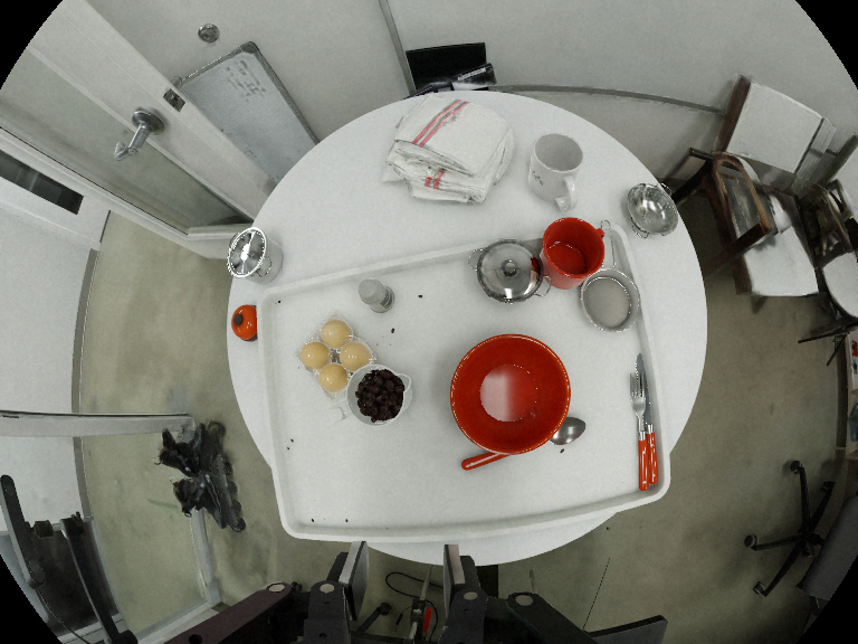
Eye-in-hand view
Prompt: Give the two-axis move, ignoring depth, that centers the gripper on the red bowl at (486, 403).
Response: Jog 3.8 inches to the right and 1.2 inches up.

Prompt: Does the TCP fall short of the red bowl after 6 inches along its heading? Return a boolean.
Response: true

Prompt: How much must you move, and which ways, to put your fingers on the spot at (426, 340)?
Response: Go 0.3 inches to the right, 4.9 inches up and 14.6 inches forward.

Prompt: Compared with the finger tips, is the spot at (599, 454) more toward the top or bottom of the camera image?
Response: The spot at (599, 454) is nearer the top of the camera image than the finger tips.

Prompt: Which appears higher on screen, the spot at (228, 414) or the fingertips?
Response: The spot at (228, 414) is higher in the image.

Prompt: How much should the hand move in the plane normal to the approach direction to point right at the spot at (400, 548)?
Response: The sideways and vertical offset from the gripper's axis to the spot at (400, 548) is 1.4 inches to the left and 8.8 inches down.

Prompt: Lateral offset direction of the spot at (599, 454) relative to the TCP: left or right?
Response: Right, judging by the image.

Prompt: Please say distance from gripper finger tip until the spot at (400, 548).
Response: Close to 16.7 inches.

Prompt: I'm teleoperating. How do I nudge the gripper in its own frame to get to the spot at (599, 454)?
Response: In the end effector's own frame, reaching the spot at (599, 454) takes a move of 10.6 inches to the right, 2.2 inches down and 12.3 inches forward.

